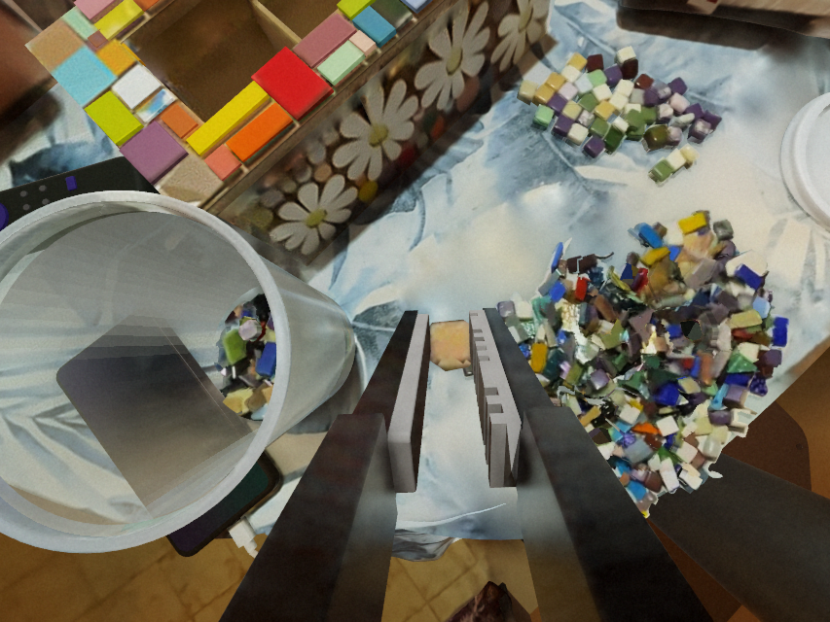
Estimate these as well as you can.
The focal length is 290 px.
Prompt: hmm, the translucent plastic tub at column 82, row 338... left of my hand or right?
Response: Left

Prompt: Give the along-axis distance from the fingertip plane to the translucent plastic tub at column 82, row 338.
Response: ~4.3 centimetres

